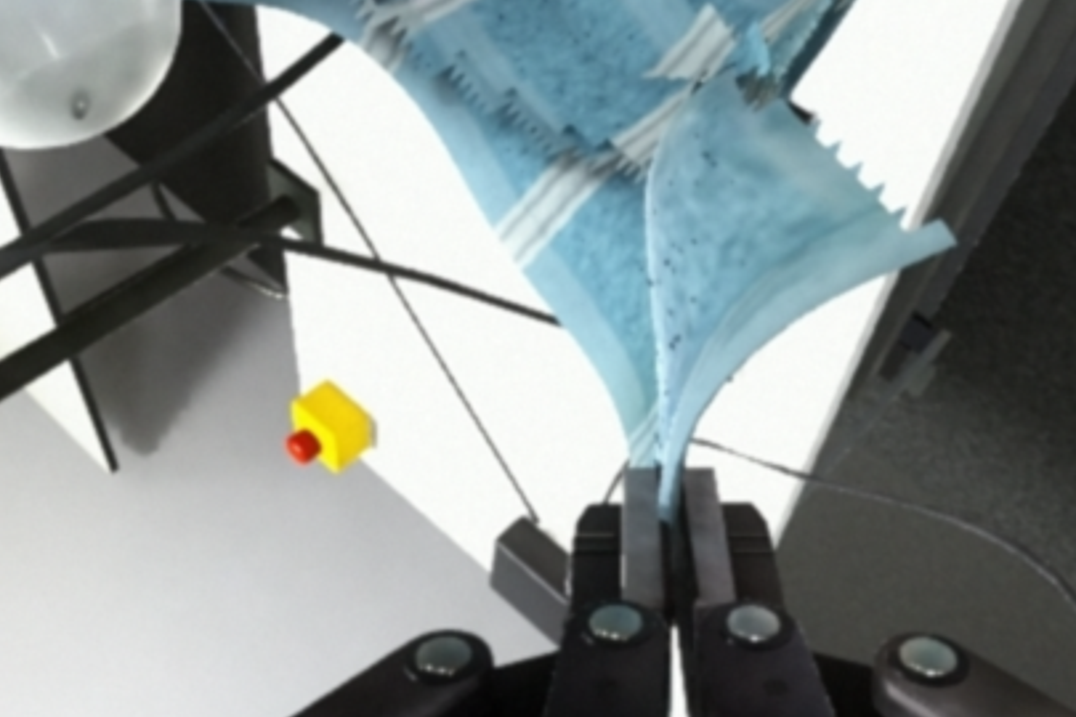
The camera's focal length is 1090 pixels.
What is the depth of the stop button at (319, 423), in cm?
136.9
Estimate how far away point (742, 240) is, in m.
0.12
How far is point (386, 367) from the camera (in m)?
1.25
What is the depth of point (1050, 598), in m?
1.85
